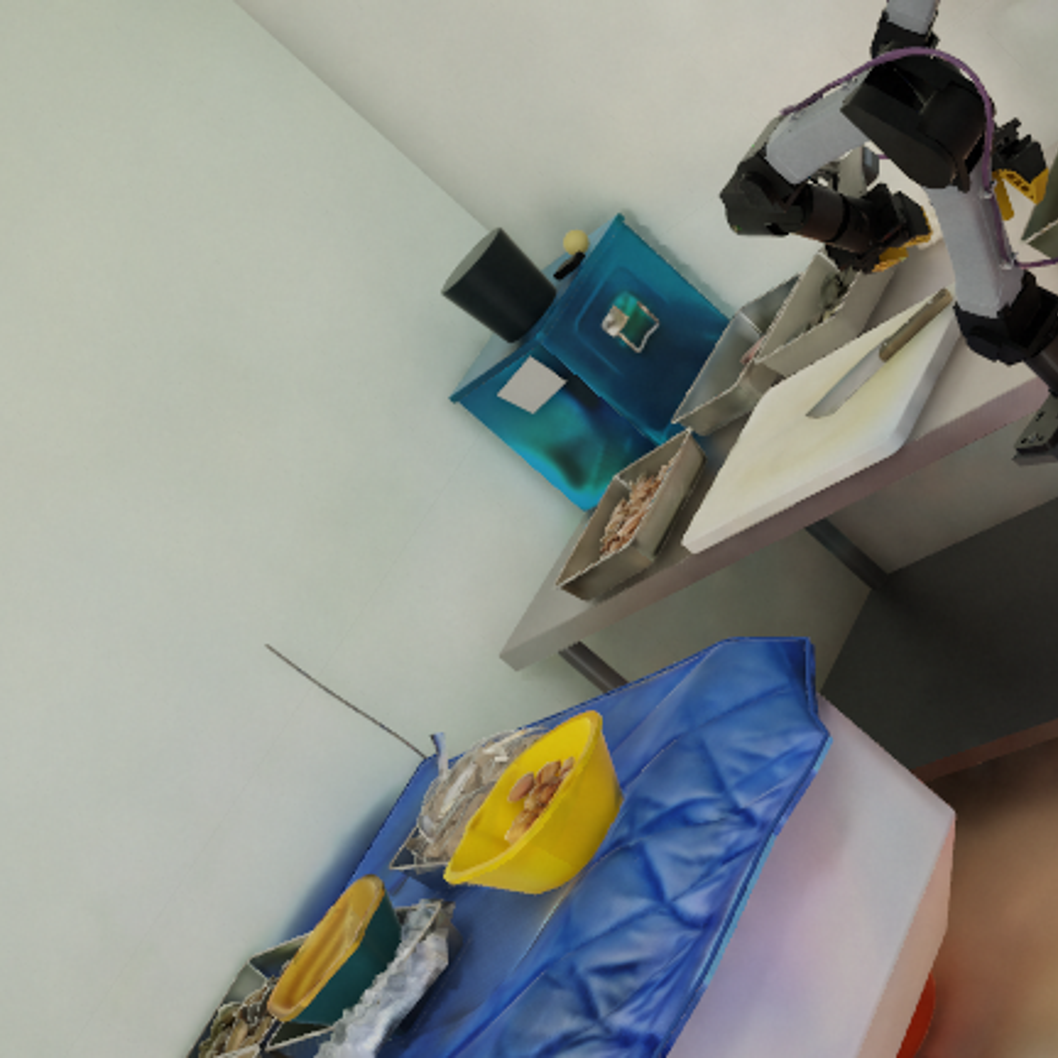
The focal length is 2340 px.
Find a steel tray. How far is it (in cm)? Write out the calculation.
Location: (713, 410)
Opposite edges: (701, 435), (799, 271)
Apparent span = √((799 - 701)² + (435 - 271)²) = 191 px
Physical span ≈ 28.7 cm
Distance from the camera = focal length × physical span / apparent span = 2340 × 28.7 / 191 = 351.6 cm
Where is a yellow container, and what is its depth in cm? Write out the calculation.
Location: (483, 863)
Opposite edges: (497, 886), (602, 737)
Apparent span = √((602 - 497)² + (886 - 737)²) = 182 px
Physical span ≈ 20.7 cm
Distance from the camera = focal length × physical span / apparent span = 2340 × 20.7 / 182 = 266.1 cm
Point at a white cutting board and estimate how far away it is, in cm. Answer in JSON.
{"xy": [767, 446], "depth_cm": 312.4}
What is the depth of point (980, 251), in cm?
233.6
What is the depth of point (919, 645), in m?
3.645
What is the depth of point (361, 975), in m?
2.728
